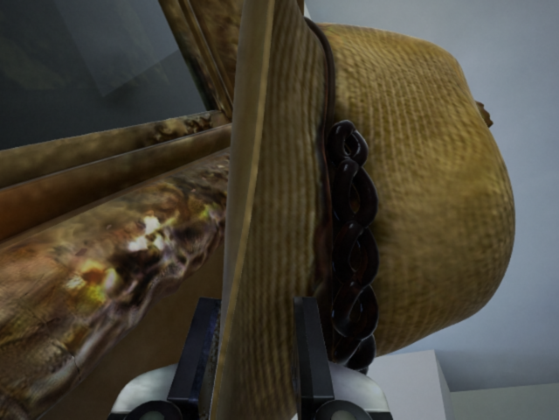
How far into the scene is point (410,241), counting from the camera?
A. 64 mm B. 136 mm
B.
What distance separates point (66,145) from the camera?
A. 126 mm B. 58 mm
A.
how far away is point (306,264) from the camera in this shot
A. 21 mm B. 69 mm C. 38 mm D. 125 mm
D.
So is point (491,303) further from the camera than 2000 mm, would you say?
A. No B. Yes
A.
